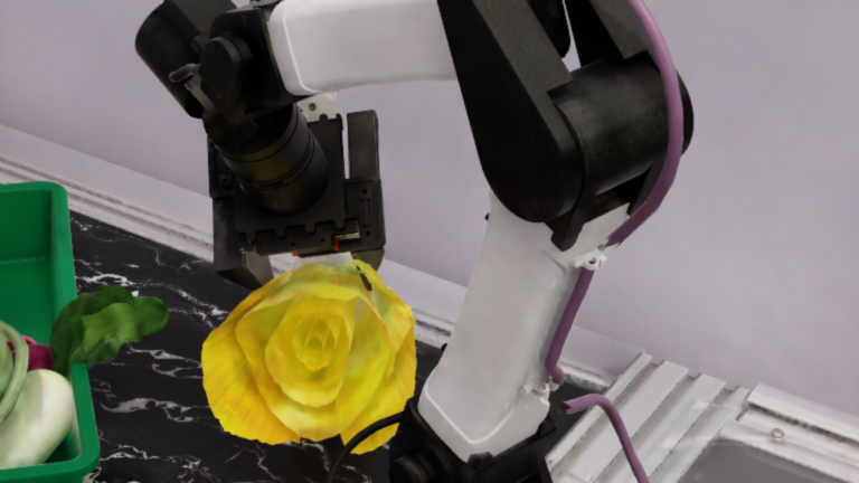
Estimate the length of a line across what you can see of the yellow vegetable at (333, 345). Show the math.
Physical size ≈ 14.6 cm
Opposite edges: (223, 430), (399, 296)
Apparent size = √((399 - 223)² + (430 - 296)²) = 221 px
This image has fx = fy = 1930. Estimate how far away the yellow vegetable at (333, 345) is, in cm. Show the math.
Distance from the camera = focal length × physical size / apparent size = 1930 × 14.6 / 221 = 127.5 cm
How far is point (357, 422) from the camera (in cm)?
127.8
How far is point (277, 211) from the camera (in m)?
1.252
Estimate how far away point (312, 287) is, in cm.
124.9
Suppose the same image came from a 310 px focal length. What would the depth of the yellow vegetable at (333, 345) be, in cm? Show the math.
Distance from the camera = focal length × physical size / apparent size = 310 × 14.6 / 221 = 20.5 cm
